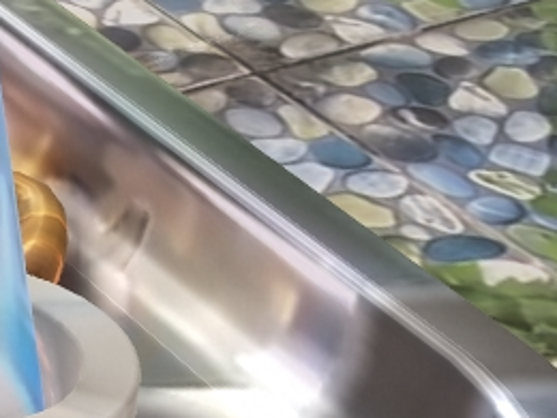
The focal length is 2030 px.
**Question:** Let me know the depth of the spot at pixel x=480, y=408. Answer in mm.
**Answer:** I'd say 258 millimetres.

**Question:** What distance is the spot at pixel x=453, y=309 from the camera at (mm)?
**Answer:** Somewhere near 271 millimetres.

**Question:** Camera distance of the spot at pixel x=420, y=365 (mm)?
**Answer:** Estimated at 266 millimetres.

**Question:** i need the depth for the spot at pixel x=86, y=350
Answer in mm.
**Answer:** 255 millimetres or so.

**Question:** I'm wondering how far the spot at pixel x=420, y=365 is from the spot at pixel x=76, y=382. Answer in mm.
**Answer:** Around 45 millimetres.

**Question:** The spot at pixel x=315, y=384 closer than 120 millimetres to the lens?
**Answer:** Nope.

